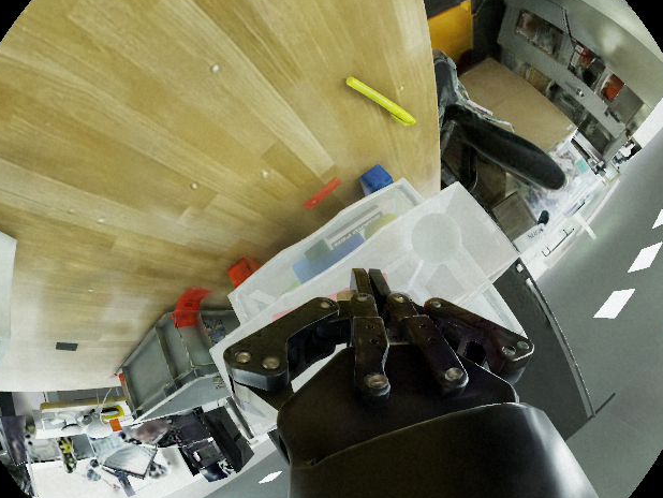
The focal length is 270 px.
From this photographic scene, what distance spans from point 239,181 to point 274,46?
0.452 ft

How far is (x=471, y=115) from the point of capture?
0.93 m

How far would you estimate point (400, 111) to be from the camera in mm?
280

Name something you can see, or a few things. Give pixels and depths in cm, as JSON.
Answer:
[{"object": "yellow marker", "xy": [361, 86], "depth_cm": 22.3}, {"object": "gray plastic bin", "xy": [179, 380], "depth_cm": 32.5}]

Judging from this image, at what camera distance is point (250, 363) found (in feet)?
0.26

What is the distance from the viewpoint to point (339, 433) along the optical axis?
60mm

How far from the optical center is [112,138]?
5.39 inches

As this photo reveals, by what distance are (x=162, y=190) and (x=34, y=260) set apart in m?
0.16

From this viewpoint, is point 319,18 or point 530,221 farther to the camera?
point 530,221

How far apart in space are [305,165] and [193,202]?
12.8cm

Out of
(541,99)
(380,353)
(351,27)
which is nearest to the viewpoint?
(380,353)

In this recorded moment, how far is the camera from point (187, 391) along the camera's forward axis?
20.67 inches

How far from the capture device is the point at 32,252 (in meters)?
0.14

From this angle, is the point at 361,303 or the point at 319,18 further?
the point at 319,18

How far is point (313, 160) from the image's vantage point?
0.29m

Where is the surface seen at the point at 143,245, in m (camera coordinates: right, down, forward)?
(-0.199, -0.004, 0.235)

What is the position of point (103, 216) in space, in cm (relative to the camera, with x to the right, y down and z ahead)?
(-20.3, -3.0, 17.7)

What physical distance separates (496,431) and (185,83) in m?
0.23
